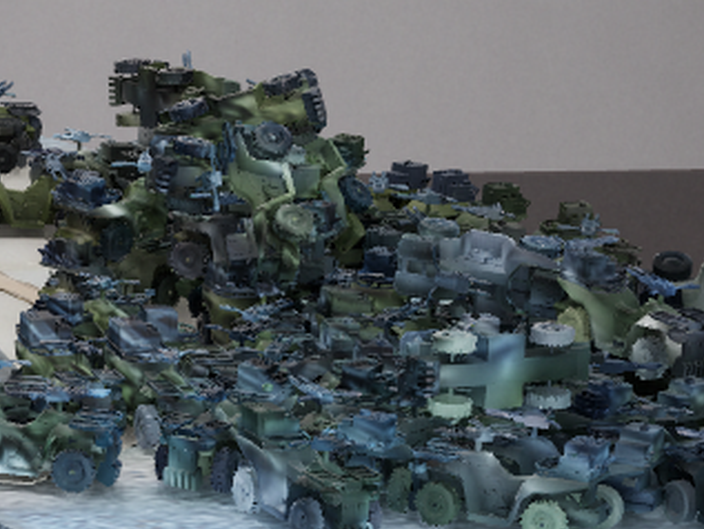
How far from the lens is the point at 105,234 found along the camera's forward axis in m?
4.79

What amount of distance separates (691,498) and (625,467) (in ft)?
0.27

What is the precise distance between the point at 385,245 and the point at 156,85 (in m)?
0.38

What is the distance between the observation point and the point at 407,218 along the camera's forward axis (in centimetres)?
514.2

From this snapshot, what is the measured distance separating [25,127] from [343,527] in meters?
1.82

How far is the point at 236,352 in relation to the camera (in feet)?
14.53

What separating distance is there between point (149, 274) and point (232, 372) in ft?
1.75

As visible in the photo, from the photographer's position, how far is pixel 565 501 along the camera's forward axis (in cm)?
404.6

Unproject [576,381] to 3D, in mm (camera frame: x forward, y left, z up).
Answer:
(4233, -226, -118)

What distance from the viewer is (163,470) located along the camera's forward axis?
164.05 inches

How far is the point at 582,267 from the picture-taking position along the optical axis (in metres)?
4.48

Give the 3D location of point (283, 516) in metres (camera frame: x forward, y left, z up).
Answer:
(4.029, 0.066, -0.243)

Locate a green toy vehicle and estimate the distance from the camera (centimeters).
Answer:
(340, 494), 397.3 centimeters

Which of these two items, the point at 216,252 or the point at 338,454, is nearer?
the point at 338,454

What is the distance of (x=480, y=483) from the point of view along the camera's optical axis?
13.390 ft

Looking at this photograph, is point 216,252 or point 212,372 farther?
point 216,252

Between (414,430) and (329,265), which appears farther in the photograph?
(329,265)

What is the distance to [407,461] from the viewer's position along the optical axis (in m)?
4.14
